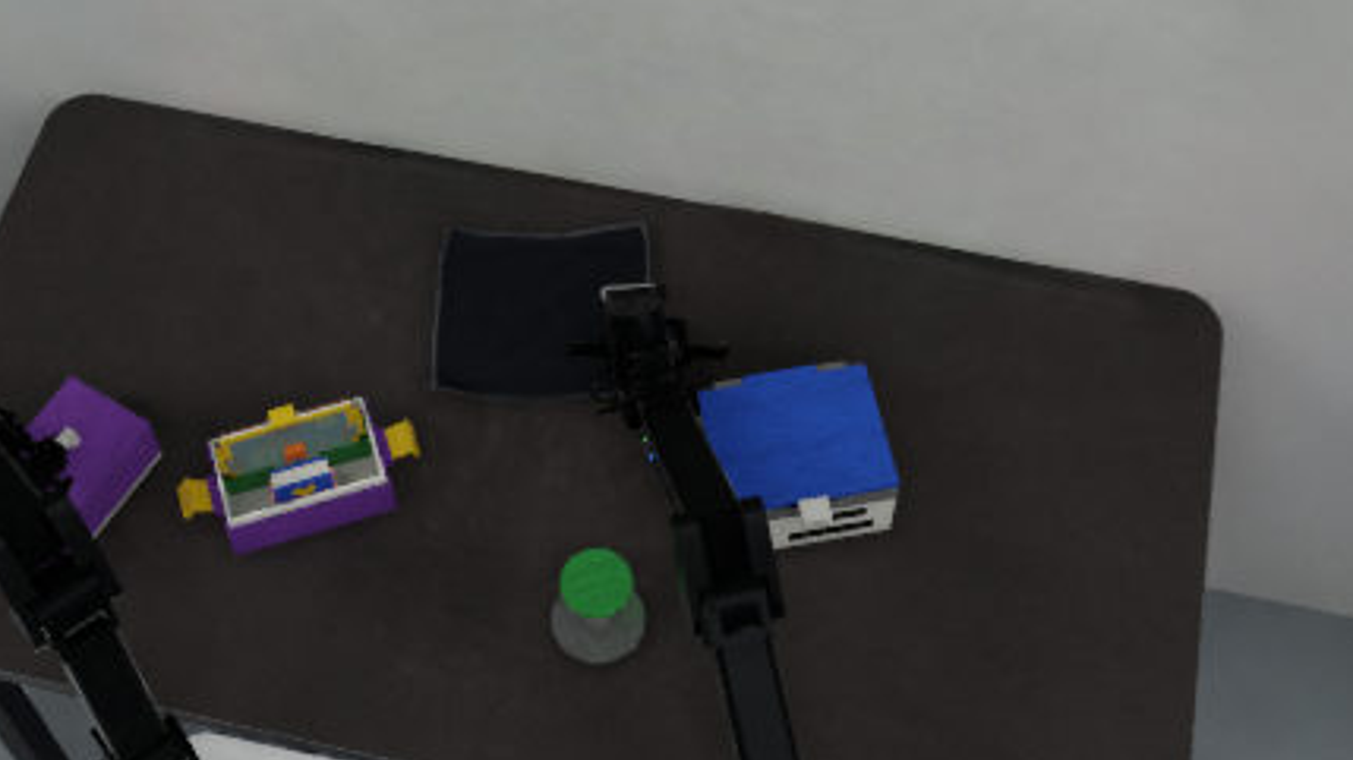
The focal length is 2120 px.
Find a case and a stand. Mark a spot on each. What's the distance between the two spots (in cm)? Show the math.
Case: at (253, 531), depth ≈ 220.4 cm
Stand: at (597, 632), depth ≈ 216.5 cm
Offset across the image ≈ 36.9 cm
Depth offset = 220.4 − 216.5 = 3.9 cm
Straight-line distance = √(offset across the image² + depth offset²) = √(36.9² + 3.9²) = 37.1 cm
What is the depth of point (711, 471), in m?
1.97
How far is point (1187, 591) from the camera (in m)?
2.18
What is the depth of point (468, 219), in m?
2.47
